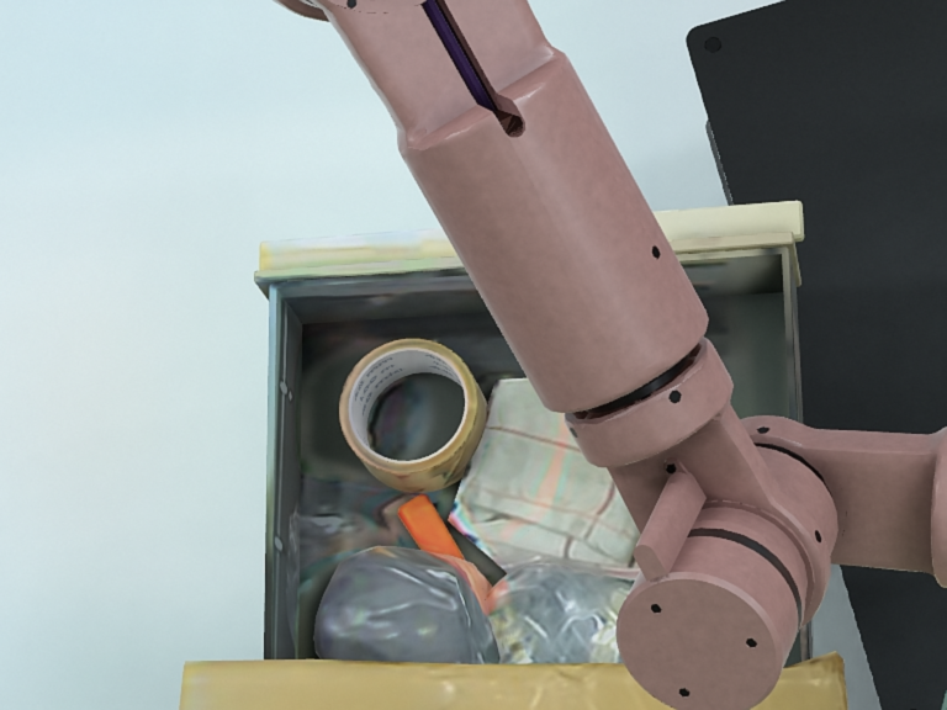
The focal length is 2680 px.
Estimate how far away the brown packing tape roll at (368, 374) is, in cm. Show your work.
True size ~ 9.1 cm
Edges: (358, 458), (471, 373)
Size in the image = sqrt((471 - 358)**2 + (458 - 373)**2) = 141 px
Depth = focal length * true size / size in the image = 2680 * 9.1 / 141 = 173.0 cm
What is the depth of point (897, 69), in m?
1.986
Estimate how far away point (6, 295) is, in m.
2.423
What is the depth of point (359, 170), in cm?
239.7
